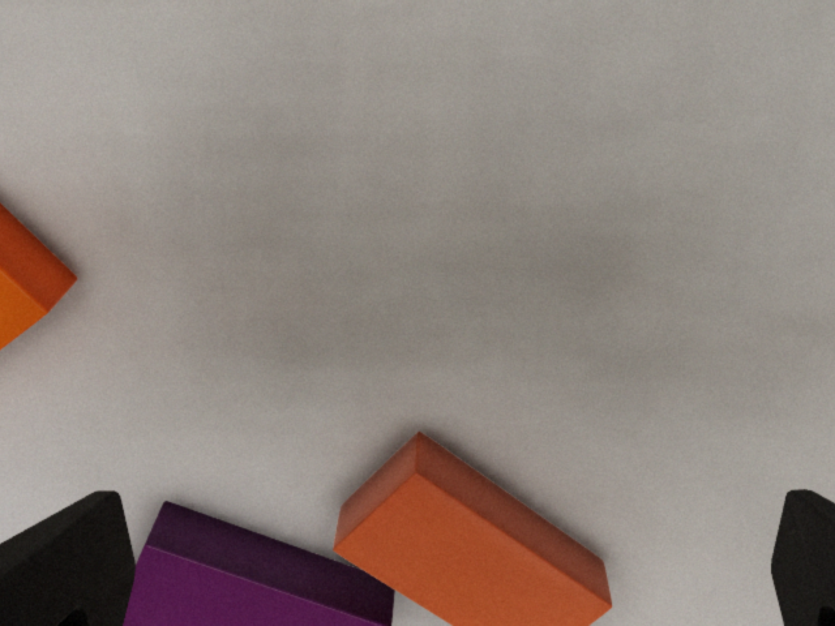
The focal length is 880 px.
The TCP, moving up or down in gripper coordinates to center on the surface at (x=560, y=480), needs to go 47 millimetres down.
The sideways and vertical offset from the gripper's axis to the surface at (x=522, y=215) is 13 millimetres to the right and 17 millimetres up.
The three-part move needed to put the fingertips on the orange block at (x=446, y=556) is 2 millimetres to the left, 55 millimetres down and 53 millimetres forward.
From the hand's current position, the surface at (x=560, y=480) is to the right.
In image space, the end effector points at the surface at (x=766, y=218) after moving up.
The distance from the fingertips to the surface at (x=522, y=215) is 71 millimetres.
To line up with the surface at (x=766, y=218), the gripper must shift right.
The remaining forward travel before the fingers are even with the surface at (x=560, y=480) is 68 millimetres.
